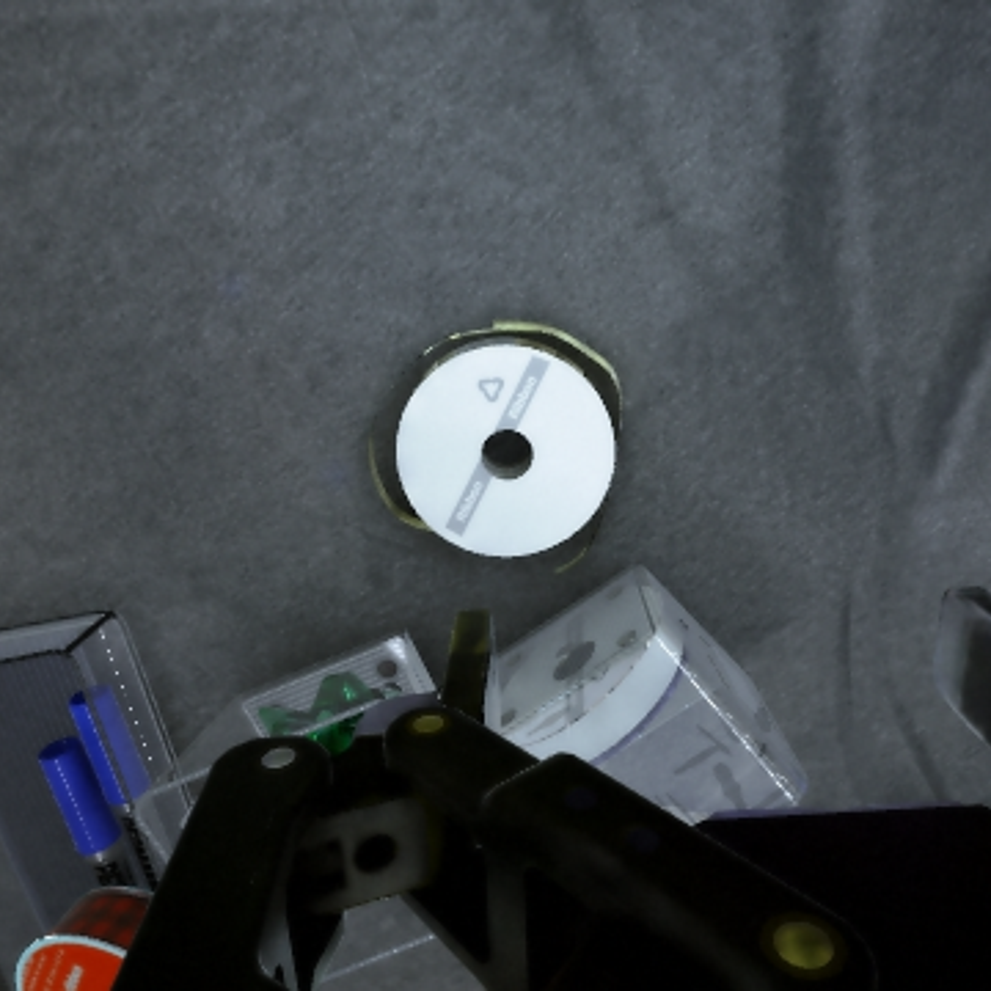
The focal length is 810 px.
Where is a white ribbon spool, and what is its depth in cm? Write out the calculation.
Position in the image: (439, 428)
Opposite edges: (424, 528), (580, 371)
Apparent size = √((580 − 424)² + (528 − 371)²) = 221 px
Actual size ≈ 8.5 cm
Distance = focal length × actual size / apparent size = 810 × 8.5 / 221 = 31.2 cm
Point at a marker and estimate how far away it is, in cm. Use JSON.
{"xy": [83, 824], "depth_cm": 33.0}
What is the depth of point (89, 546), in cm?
32.2
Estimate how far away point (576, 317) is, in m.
0.314
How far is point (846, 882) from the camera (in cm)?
8.2
